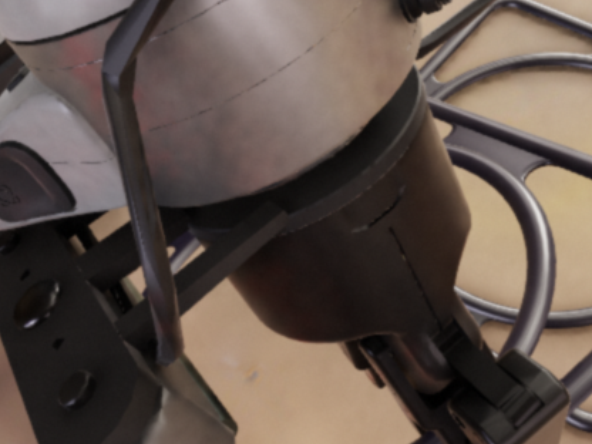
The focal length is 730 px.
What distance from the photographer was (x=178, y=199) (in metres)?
0.168

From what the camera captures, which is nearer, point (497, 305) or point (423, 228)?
point (423, 228)

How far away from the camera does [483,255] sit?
573mm

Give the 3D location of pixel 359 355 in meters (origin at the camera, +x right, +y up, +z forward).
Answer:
(0.024, -0.049, 0.266)

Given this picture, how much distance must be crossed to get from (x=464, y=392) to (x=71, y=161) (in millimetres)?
123

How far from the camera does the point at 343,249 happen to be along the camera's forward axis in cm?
18.0

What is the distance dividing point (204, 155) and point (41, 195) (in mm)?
59

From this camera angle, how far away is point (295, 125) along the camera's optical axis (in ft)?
0.502

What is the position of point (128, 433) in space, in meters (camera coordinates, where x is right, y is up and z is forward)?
(-0.033, -0.041, 0.142)

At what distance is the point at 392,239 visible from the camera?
0.183m

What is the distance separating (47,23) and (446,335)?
5.23 inches

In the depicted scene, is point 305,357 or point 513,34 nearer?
point 305,357

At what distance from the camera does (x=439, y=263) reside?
19.6cm

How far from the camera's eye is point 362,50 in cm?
15.4

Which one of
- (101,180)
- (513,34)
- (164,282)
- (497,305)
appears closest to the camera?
(164,282)

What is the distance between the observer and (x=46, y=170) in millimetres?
181

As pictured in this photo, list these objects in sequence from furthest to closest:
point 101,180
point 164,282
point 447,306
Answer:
point 447,306 → point 101,180 → point 164,282

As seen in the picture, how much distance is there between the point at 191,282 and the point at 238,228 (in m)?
0.018

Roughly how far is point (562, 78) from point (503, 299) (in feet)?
0.734

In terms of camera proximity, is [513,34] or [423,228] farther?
[513,34]

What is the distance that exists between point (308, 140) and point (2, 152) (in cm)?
7.8

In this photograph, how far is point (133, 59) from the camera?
120 millimetres

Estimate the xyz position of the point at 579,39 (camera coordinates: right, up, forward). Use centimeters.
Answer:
(25.9, 16.6, 66.3)
